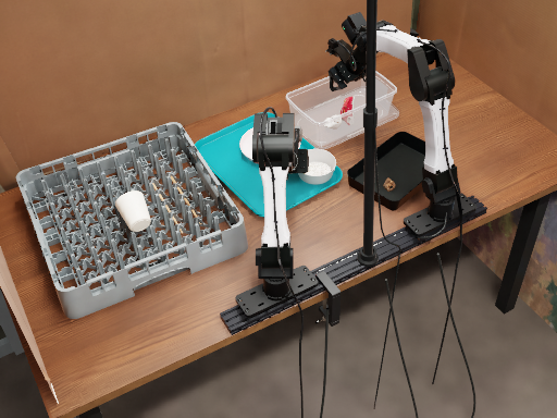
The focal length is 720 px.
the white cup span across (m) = 0.07
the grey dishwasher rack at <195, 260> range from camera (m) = 1.83
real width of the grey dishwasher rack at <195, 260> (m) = 0.50
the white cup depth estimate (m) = 1.82
